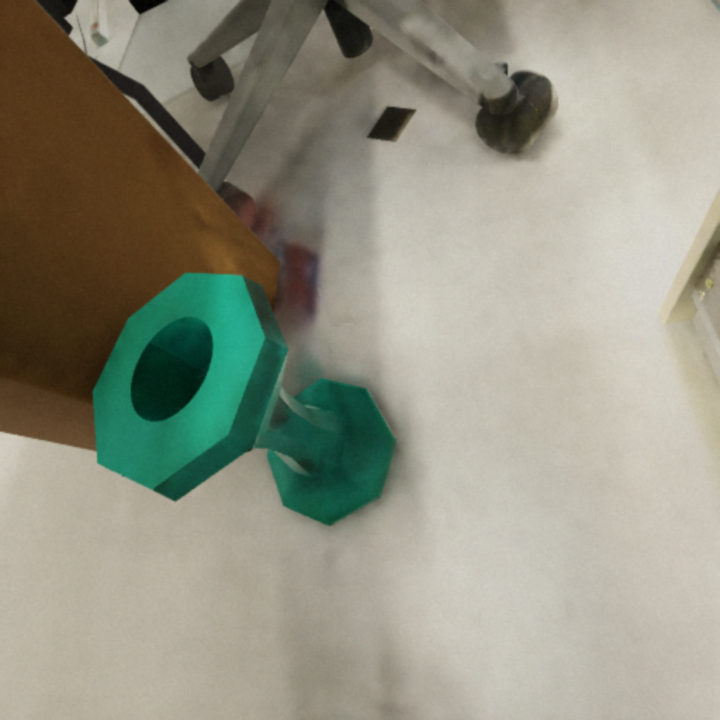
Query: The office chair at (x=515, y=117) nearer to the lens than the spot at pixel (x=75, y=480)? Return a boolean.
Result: True
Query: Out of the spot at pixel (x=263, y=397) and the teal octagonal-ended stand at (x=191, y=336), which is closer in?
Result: The spot at pixel (x=263, y=397).
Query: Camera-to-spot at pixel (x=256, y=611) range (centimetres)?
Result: 36.2 centimetres.
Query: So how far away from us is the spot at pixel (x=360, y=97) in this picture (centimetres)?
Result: 60.5 centimetres.
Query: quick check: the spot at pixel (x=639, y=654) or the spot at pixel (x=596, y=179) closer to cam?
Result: The spot at pixel (x=639, y=654).
